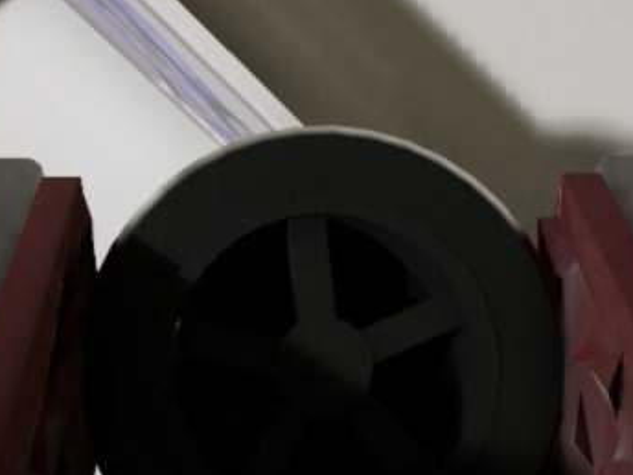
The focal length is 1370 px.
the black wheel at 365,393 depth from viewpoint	67 mm.
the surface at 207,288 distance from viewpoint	73 mm.
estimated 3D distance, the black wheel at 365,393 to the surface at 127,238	14 mm.
